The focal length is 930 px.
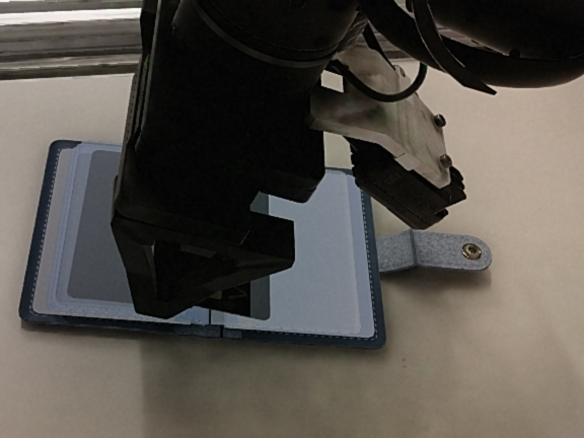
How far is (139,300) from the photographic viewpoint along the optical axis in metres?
0.370

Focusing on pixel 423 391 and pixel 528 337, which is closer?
pixel 423 391

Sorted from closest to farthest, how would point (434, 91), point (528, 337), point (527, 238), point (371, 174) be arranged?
point (371, 174) < point (528, 337) < point (527, 238) < point (434, 91)

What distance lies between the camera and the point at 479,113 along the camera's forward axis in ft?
1.716

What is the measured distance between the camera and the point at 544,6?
10.90 inches

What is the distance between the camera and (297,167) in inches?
12.52

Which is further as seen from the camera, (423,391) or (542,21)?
(423,391)

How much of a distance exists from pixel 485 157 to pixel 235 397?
20.4 cm

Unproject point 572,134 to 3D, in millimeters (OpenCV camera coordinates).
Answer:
(157, -48, 525)

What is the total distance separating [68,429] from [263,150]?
137 millimetres

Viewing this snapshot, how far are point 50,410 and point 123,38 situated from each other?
0.237 m

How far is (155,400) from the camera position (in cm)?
37.3

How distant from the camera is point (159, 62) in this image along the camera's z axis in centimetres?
32.2

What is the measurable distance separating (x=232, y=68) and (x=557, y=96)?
29.3 cm

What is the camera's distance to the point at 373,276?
16.91 inches

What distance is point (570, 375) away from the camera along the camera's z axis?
1.373ft

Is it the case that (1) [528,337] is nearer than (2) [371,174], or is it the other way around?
(2) [371,174]

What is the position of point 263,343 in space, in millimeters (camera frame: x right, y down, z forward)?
(-12, 54, 400)

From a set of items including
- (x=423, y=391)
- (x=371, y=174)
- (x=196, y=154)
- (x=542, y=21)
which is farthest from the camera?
(x=423, y=391)

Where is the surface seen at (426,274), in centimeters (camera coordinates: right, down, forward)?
(6.4, 2.6, 44.1)

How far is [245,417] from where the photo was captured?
0.376 metres

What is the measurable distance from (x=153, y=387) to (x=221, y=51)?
0.481 feet

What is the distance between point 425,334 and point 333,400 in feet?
0.190
